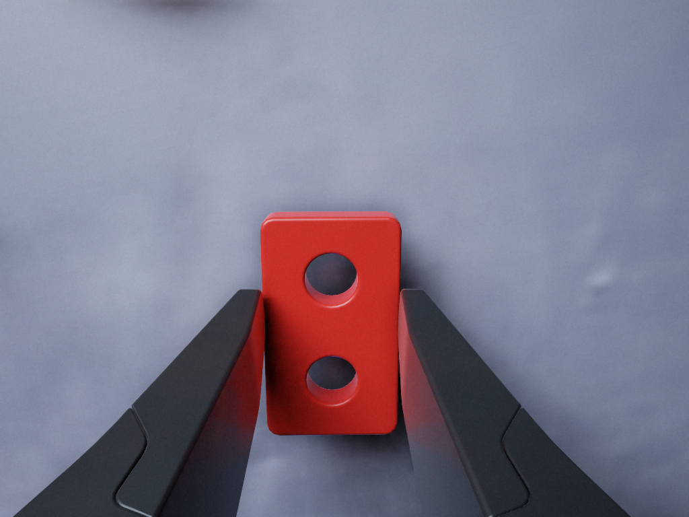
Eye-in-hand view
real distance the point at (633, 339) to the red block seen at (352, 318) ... 64 millimeters
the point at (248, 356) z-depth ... 96 millimeters
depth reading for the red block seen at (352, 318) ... 113 millimeters
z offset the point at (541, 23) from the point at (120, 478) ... 48 millimeters
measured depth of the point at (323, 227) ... 109 millimeters
